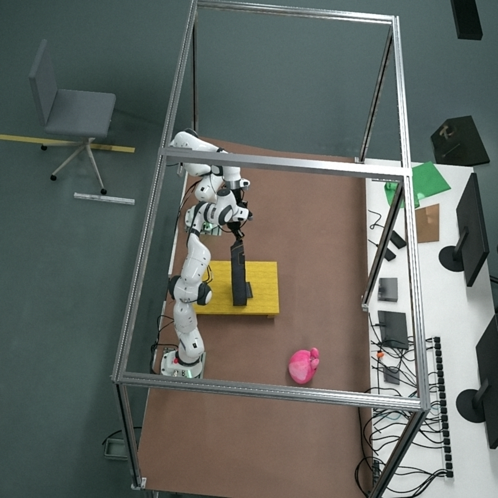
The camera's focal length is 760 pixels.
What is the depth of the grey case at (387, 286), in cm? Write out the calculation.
Actual size ≈ 15.2 cm
Edge pixels: (387, 277), (387, 301)
Apparent size = 301 - 277 = 24 px
Distance from the camera = focal length * actual size / apparent size = 760 * 15.2 / 24 = 481.3 cm
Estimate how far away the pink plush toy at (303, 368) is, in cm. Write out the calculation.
Actual size ≈ 18.4 cm
Edge pixels: (303, 350), (303, 383)
Apparent size = 383 - 350 = 33 px
Distance from the camera = focal length * actual size / apparent size = 760 * 18.4 / 33 = 423.8 cm
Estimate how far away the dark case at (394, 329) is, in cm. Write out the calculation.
Actual size ≈ 16.0 cm
Edge pixels: (380, 331), (406, 328)
Apparent size = sqrt((406 - 380)^2 + (331 - 328)^2) = 26 px
Distance from the camera = focal length * actual size / apparent size = 760 * 16.0 / 26 = 467.7 cm
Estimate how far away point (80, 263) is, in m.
5.495
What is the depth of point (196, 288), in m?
3.639
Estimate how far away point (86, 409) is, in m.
4.821
